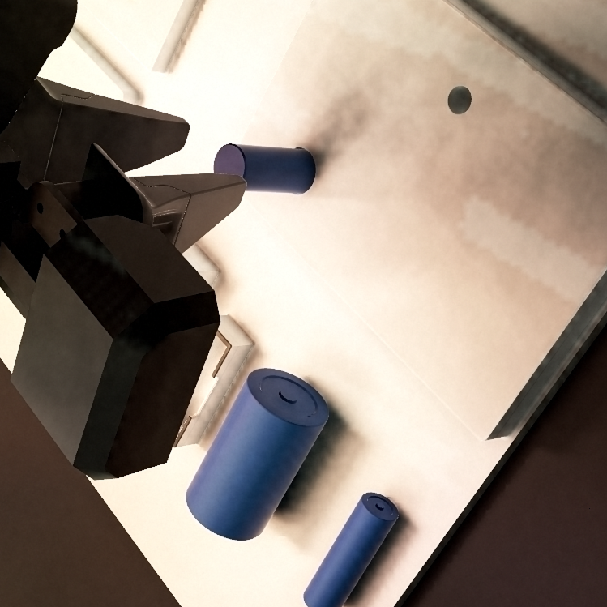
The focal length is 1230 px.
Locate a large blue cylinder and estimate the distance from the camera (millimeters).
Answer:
[238,494], 449 millimeters

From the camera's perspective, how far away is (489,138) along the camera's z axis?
390mm

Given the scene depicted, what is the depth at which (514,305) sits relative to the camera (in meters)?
0.387

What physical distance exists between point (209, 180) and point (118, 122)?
0.038 m

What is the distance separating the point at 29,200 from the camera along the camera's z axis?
1.088 ft

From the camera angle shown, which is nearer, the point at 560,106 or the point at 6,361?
the point at 560,106

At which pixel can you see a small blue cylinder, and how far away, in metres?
(279,174), 0.426 metres

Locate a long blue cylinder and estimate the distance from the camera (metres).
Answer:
[331,587], 0.442 metres

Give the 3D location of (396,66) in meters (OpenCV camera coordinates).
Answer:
(0.031, -0.080, 0.414)

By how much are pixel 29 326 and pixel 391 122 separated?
156mm

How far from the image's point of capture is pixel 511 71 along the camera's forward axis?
38.4 centimetres

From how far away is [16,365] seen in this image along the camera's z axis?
326 mm

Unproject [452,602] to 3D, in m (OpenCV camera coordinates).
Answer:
(0.052, 0.105, 0.432)

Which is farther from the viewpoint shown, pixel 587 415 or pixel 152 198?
pixel 587 415

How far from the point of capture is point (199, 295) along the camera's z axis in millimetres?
299

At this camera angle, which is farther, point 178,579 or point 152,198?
point 178,579

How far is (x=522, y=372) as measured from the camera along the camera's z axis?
0.386 metres

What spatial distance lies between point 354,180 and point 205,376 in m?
0.118

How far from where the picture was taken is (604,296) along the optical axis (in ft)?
1.237

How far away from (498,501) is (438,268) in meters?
0.082
